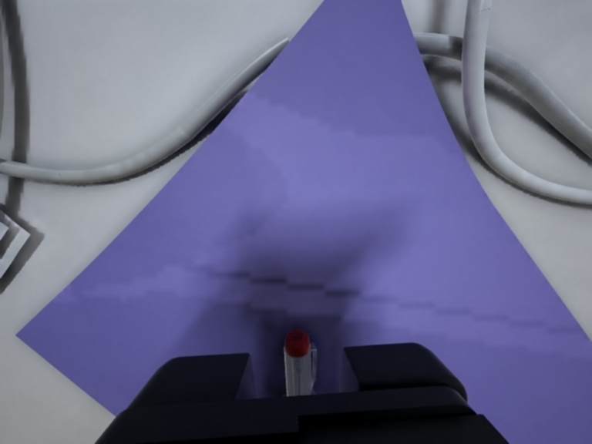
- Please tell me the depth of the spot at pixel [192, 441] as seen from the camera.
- Relative to the camera, the spot at pixel [192, 441] sits at a depth of 2.6 cm.
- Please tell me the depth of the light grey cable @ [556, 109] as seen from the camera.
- In this image, the depth of the light grey cable @ [556, 109] is roughly 9.8 cm.
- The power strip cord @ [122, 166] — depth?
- The power strip cord @ [122, 166] is at a depth of 9.6 cm.
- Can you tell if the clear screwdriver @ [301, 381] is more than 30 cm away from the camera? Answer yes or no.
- No.
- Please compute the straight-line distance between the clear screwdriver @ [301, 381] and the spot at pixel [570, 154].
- Straight-line distance, the clear screwdriver @ [301, 381] to the spot at pixel [570, 154]: 20.3 cm.
